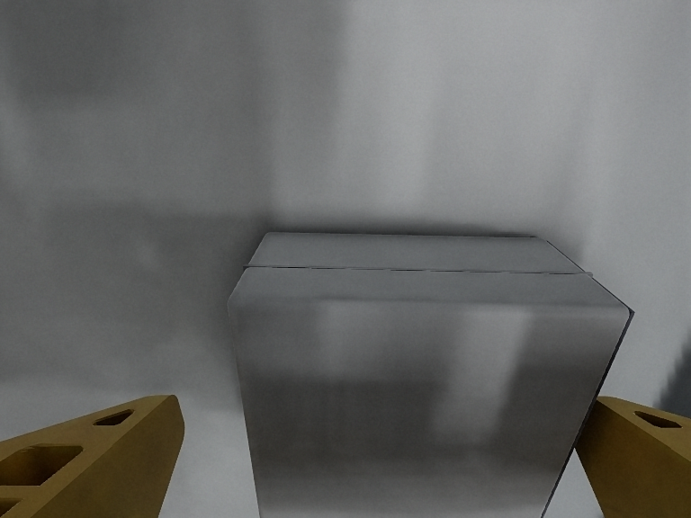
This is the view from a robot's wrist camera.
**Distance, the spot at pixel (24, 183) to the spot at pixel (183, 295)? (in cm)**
~4.7 cm

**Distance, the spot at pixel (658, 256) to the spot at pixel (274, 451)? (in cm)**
~11.0 cm

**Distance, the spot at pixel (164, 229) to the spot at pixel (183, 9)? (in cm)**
~5.1 cm

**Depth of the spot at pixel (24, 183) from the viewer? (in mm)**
~90 mm

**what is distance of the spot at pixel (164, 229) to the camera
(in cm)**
~9.5 cm

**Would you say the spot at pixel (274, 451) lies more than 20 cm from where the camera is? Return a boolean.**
False

